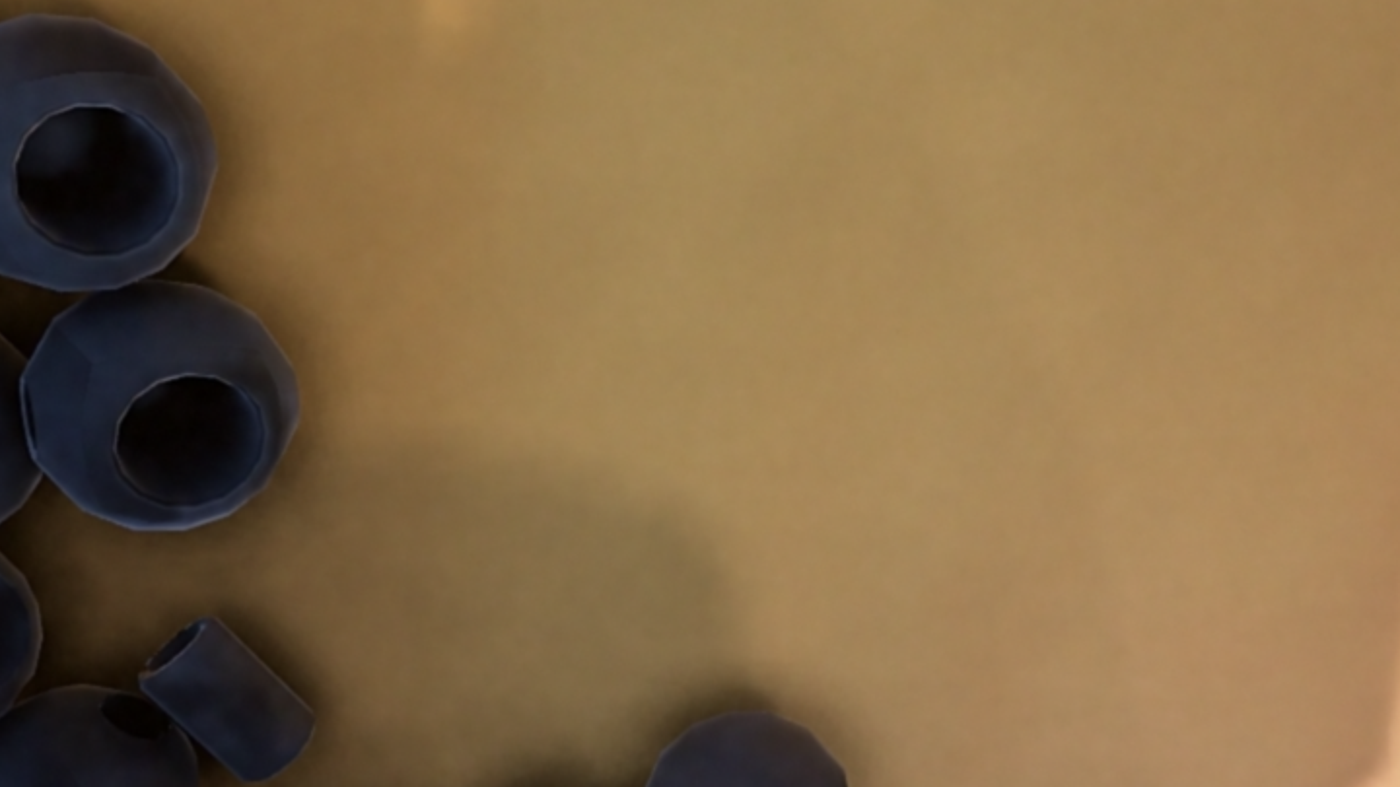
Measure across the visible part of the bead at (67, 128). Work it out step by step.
Actual span ≈ 1.7 cm
Edge pixels: (21, 279), (100, 23)
Span in the image = √((100 − 21)² + (279 − 23)²) = 268 px
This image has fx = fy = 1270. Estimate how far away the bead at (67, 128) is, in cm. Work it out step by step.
Depth = focal length × actual span / span in the image = 1270 × 1.7 / 268 = 8.1 cm
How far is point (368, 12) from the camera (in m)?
0.09
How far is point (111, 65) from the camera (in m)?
0.08
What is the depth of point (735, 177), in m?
0.10
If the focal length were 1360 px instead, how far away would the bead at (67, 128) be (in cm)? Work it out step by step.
Depth = focal length × actual span / span in the image = 1360 × 1.7 / 268 = 8.6 cm
